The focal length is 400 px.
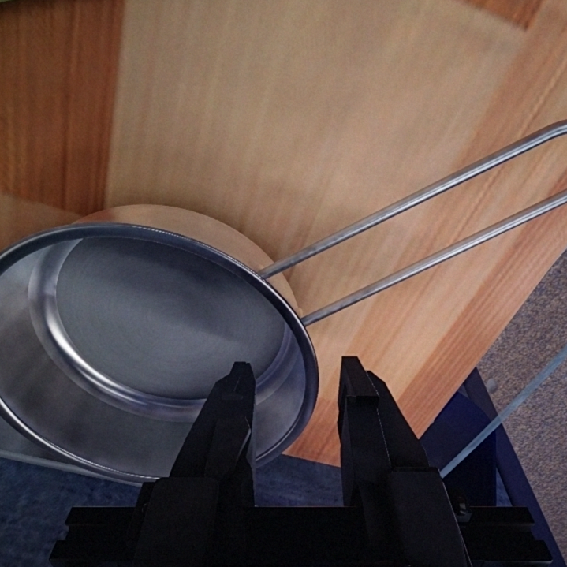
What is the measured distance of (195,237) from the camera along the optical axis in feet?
0.318

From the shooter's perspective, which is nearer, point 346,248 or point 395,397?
point 346,248

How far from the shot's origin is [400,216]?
116 mm

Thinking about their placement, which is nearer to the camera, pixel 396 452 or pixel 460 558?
pixel 460 558

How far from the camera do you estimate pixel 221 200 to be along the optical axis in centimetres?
11.5

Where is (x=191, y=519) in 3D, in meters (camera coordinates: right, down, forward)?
(-0.017, 0.044, 0.075)

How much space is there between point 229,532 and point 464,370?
0.356 ft

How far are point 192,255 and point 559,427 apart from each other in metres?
1.154

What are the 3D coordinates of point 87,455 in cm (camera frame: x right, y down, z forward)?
(-6.6, 5.8, 13.5)

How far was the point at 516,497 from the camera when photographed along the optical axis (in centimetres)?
23.6

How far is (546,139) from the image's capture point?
2.86 inches

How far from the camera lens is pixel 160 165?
0.110 m

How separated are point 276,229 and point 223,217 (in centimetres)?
1.6

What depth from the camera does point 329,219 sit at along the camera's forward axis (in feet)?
0.385

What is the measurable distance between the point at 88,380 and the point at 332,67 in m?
0.135

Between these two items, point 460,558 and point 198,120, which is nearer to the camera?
point 460,558

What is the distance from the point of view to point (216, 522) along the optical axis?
0.254 ft
